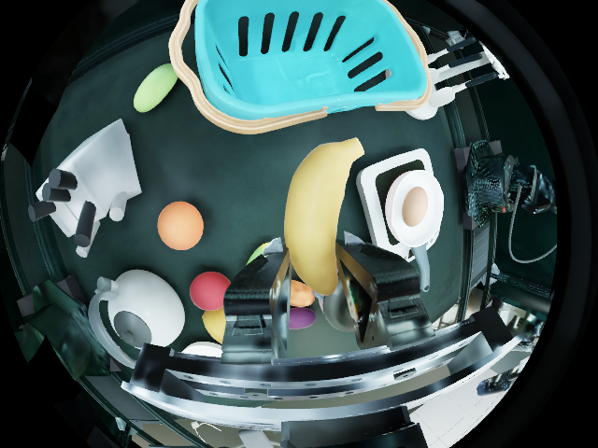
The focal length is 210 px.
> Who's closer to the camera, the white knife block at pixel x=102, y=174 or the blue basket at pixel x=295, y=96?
That would be the white knife block.
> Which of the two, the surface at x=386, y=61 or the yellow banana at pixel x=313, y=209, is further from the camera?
That's the surface at x=386, y=61.
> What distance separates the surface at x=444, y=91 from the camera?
Estimated at 24.0 cm.
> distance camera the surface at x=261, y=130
About 15.2 cm from the camera.
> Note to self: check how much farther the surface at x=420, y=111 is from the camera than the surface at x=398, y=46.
The gap is 13.7 cm.
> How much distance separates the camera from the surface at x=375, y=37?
19.3 cm, roughly.
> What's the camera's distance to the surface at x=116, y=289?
Estimated at 19.1 cm.
